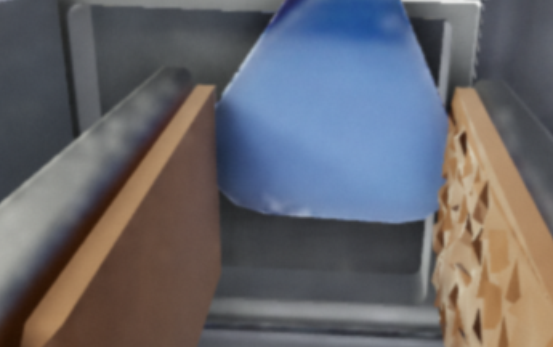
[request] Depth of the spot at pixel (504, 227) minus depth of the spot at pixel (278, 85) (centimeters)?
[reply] -2.8
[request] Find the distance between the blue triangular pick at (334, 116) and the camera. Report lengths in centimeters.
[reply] 8.1
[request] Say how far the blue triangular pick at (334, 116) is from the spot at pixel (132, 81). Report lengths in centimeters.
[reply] 2.9
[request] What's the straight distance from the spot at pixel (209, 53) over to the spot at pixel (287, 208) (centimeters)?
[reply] 2.3
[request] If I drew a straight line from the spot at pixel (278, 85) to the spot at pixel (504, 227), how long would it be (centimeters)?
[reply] 3.5
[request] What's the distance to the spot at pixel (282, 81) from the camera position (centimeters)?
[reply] 8.0
